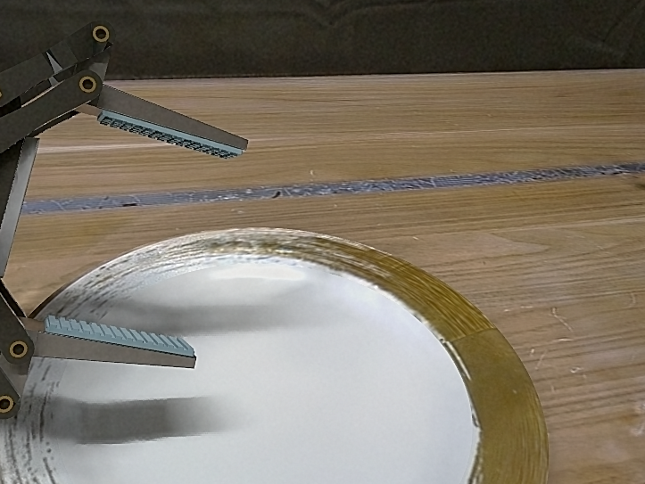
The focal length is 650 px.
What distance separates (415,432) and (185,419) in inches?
4.30

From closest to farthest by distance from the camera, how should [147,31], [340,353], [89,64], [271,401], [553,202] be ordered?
[89,64] → [271,401] → [340,353] → [553,202] → [147,31]

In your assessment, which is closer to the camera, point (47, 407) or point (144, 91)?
point (47, 407)

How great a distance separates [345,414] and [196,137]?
0.153 meters

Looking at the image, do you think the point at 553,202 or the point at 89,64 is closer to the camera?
the point at 89,64

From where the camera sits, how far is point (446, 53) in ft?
2.561

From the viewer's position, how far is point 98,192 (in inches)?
18.98

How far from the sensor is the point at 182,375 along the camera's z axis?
332 millimetres

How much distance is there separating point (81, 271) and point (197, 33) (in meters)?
0.368

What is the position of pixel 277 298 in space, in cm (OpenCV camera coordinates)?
(-2.7, 3.4, 39.2)

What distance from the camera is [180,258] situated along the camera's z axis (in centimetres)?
39.6

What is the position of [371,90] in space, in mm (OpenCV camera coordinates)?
(54, -168, 717)

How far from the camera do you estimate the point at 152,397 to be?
1.042 feet

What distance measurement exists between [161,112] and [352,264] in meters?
0.186

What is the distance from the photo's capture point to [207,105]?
2.112 feet

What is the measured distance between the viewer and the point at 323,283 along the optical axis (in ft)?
1.316

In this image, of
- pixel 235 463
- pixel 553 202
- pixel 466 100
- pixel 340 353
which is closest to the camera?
pixel 235 463

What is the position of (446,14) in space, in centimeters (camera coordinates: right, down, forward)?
(14.4, -26.5, 75.5)

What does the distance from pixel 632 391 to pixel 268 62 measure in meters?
0.508

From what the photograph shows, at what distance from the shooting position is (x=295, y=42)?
0.710 meters

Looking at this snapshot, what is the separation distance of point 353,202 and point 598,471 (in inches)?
9.94

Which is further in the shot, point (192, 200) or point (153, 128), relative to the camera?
point (192, 200)

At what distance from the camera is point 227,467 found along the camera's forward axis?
0.950 ft
